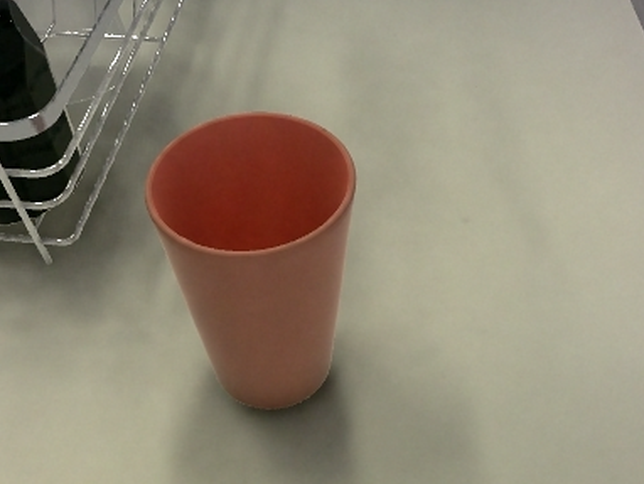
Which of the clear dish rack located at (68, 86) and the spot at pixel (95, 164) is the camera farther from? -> the spot at pixel (95, 164)
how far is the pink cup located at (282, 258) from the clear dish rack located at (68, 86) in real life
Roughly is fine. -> 17 cm
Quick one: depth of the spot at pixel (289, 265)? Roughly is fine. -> 36 cm
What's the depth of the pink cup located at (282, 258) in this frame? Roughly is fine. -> 36 cm
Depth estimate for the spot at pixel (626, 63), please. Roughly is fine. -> 64 cm
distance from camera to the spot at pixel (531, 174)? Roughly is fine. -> 56 cm
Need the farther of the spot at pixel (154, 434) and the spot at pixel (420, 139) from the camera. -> the spot at pixel (420, 139)
